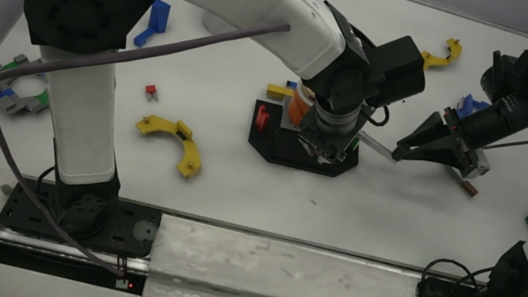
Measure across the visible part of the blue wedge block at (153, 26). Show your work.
Physical size: about 8.5 cm
Opposite edges: (144, 44), (166, 3)
Size in pixels = sqrt((166 - 144)^2 + (44 - 3)^2) = 47 px
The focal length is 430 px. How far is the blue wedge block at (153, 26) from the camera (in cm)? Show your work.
Distance from the camera = focal length * physical size / size in pixels = 430 * 8.5 / 47 = 77.8 cm
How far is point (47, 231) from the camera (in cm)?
56.4
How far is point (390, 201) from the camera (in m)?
0.75
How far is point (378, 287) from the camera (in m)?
0.66
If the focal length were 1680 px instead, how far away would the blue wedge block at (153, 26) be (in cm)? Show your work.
Distance from the camera = focal length * physical size / size in pixels = 1680 * 8.5 / 47 = 303.8 cm
